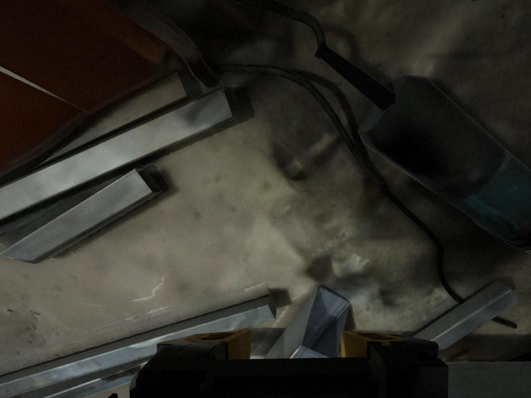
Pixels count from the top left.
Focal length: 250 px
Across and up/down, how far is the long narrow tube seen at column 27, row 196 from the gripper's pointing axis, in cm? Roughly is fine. left 25 and up 10
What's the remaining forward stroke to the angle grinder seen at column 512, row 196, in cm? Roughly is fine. 6
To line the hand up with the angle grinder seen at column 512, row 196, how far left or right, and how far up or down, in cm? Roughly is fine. right 18 and up 10
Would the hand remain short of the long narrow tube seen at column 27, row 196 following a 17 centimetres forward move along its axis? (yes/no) no
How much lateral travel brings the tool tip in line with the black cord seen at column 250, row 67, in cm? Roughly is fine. left 4
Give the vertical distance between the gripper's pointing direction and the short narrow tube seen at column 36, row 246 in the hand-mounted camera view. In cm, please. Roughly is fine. up 5
